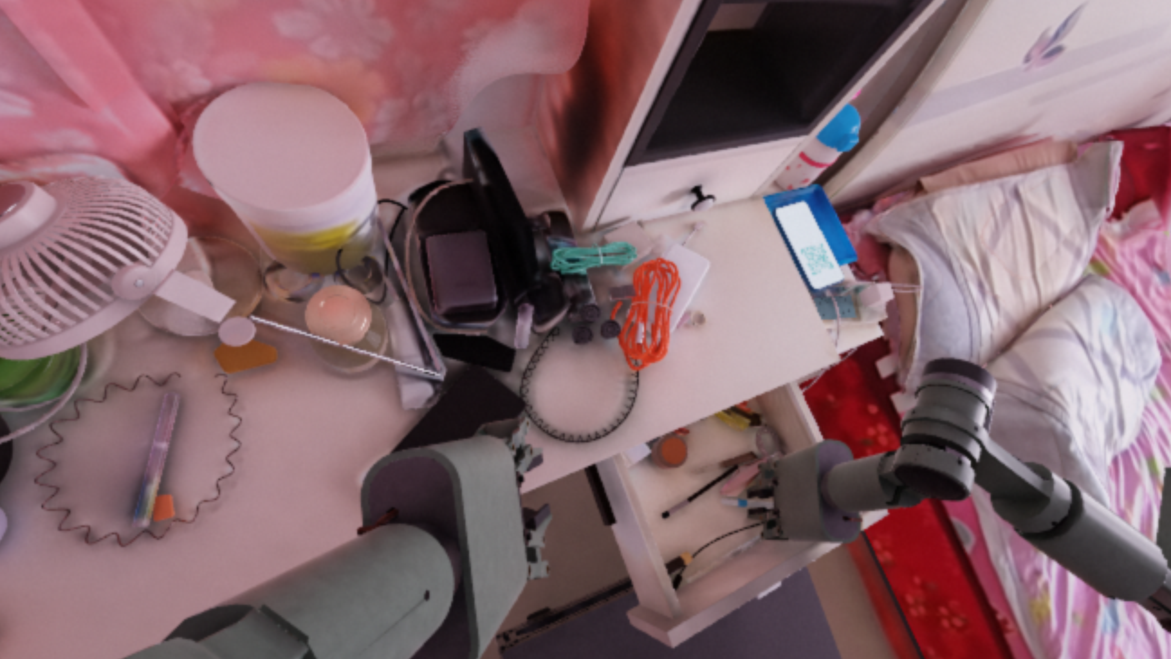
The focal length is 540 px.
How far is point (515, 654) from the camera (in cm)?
78.7
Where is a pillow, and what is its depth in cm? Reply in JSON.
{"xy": [949, 325], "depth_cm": 99.4}
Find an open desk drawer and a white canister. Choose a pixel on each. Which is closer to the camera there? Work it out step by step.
Open desk drawer: at (646, 482), depth ~ 70.3 cm
White canister: at (271, 148), depth ~ 41.6 cm
Comparison: 41.6 < 70.3
Closer to the camera: white canister
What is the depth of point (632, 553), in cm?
64.0
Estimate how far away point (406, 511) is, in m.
0.234
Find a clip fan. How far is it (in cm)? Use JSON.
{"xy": [100, 268], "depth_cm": 35.9}
